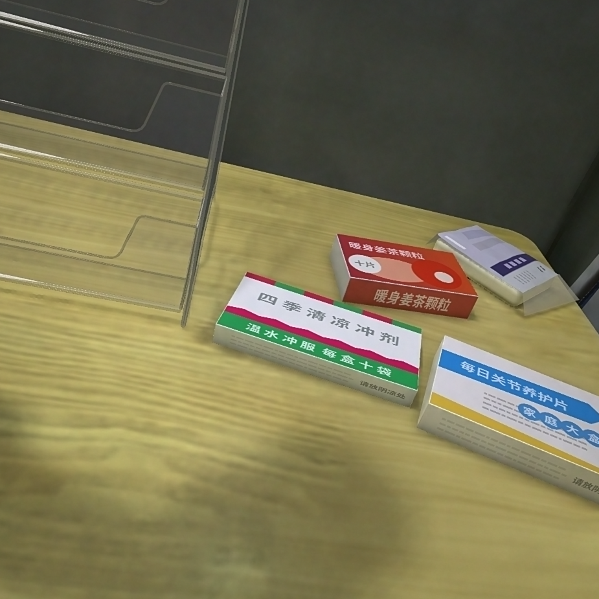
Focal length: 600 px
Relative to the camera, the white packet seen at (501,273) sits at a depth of 0.525m.
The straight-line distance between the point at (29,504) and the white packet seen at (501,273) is 0.409m.
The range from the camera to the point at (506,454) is 0.354m.
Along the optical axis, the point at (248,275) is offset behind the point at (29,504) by 0.166m.
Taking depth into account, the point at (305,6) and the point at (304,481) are 0.443m apart.
